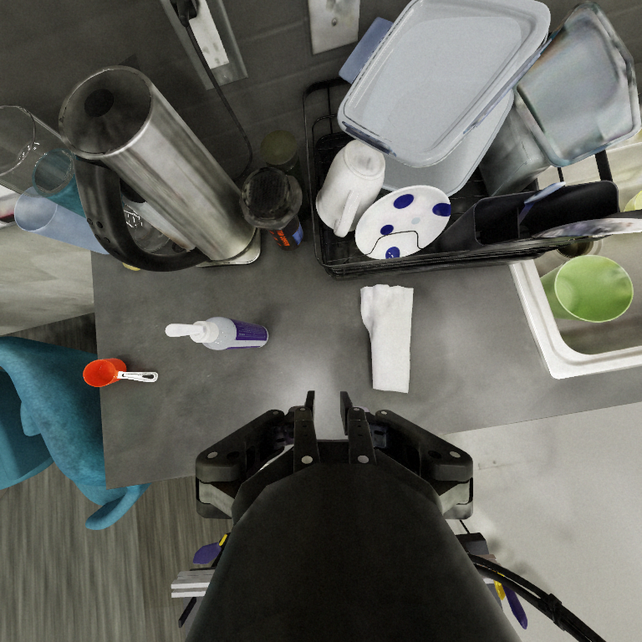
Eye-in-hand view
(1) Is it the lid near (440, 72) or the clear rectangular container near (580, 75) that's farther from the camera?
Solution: Looks like the clear rectangular container.
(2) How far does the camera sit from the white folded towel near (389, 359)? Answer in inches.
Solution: Looks like 15.0 inches.
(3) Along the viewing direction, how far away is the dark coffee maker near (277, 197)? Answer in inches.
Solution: Somewhere near 11.8 inches.
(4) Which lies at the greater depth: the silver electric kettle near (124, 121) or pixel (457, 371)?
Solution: It's pixel (457, 371).
